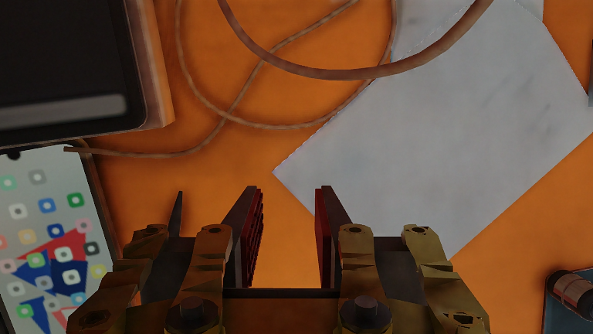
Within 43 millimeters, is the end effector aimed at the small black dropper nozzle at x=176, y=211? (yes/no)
no

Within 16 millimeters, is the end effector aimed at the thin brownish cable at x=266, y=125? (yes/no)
no

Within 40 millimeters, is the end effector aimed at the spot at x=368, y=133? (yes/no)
no

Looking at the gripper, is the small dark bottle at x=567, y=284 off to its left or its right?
right

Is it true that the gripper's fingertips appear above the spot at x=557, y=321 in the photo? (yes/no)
yes

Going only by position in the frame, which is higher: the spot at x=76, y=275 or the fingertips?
the fingertips

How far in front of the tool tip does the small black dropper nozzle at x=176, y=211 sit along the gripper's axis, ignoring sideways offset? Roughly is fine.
0.07 meters

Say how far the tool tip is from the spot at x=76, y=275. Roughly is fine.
0.17 meters

